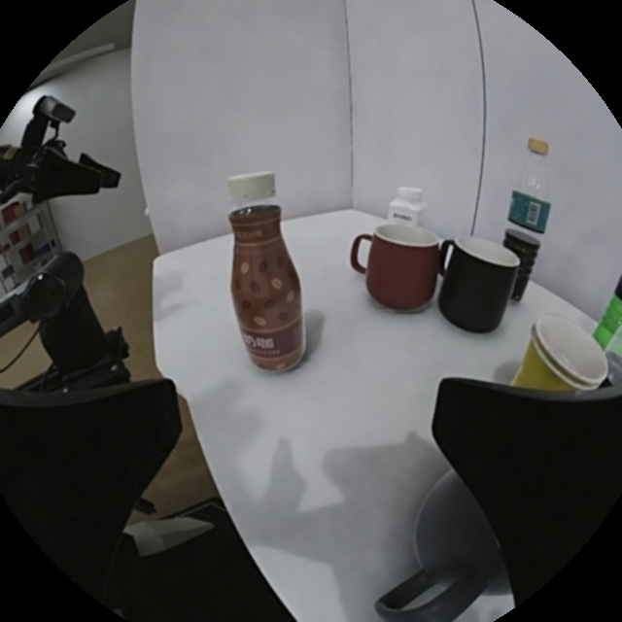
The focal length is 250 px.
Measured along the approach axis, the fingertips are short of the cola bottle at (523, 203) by 153 millimeters.
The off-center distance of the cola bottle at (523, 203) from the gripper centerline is 273 millimeters to the right.
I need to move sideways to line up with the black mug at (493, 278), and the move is 186 millimeters to the right.
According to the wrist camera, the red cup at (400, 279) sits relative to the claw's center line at 54 millimeters up.
